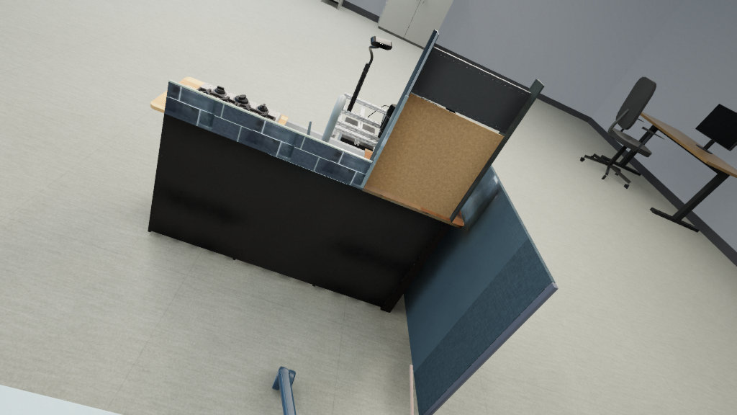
Pixel [208, 313] is at a depth of 136 cm.
Between pixel [540, 310] and pixel [144, 187], the greater distance from the camera belongs to pixel [540, 310].
The distance between the lens and pixel [568, 279] is 256 cm.
Pixel [304, 316] appears at a camera distance of 151 cm.
Relative to the camera, pixel [516, 297] sits at a depth of 110 cm.
